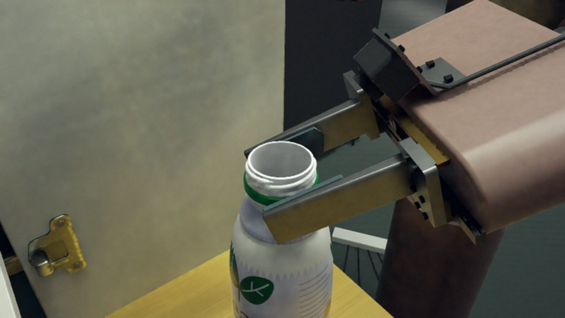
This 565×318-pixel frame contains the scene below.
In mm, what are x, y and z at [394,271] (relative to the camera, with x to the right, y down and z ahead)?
(198, 199, 775)

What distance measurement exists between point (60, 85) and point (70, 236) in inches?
4.98

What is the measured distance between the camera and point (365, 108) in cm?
25.6

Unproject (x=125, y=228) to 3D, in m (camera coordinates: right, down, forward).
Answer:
(-0.138, 0.061, 0.385)

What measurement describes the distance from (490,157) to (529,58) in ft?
0.22

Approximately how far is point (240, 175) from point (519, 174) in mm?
305

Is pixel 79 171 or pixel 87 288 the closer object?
pixel 79 171

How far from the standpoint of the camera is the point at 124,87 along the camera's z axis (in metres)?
0.32

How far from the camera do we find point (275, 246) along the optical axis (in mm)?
235

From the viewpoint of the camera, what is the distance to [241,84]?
1.287 feet

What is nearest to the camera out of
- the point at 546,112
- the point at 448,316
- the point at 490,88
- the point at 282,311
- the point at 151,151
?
the point at 546,112

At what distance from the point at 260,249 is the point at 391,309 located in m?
0.66

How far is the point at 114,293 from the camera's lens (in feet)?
1.35

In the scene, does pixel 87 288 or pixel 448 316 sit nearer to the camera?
pixel 87 288

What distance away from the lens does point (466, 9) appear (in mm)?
265

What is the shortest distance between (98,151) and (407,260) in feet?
1.83

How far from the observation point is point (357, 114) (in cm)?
25.7

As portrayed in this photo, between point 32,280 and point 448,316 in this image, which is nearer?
point 32,280

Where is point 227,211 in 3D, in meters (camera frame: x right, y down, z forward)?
(-0.057, 0.055, 0.460)

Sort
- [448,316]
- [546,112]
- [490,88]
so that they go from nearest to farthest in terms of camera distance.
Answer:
[546,112] → [490,88] → [448,316]

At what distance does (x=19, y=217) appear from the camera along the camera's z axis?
0.32 m

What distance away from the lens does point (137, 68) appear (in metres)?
0.32

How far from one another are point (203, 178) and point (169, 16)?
156mm
